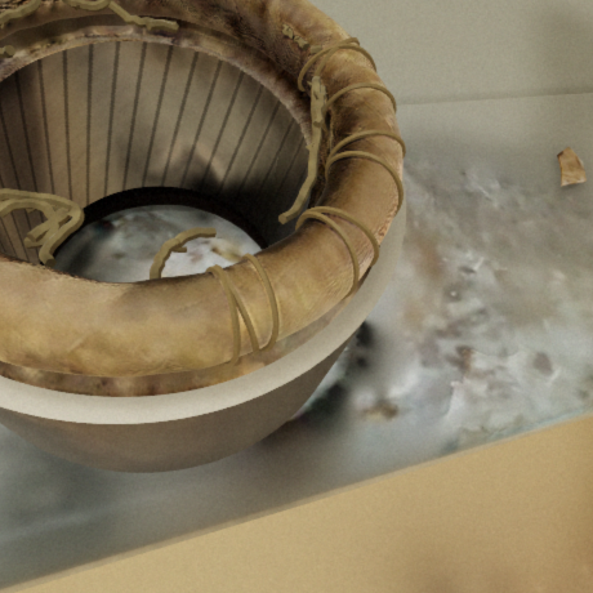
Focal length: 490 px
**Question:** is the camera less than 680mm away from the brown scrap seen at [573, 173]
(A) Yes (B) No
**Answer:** (A) Yes

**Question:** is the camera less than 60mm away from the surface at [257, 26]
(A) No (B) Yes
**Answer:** (A) No

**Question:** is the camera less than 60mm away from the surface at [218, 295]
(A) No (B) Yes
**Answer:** (A) No

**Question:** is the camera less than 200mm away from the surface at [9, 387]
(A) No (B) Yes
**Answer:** (B) Yes

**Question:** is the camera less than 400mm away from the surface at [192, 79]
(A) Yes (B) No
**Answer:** (A) Yes

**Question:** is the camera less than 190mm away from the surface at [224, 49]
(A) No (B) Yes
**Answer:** (B) Yes

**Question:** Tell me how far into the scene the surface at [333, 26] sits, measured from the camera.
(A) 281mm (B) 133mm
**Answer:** (B) 133mm

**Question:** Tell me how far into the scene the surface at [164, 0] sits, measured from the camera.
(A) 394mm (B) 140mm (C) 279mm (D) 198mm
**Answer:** (B) 140mm

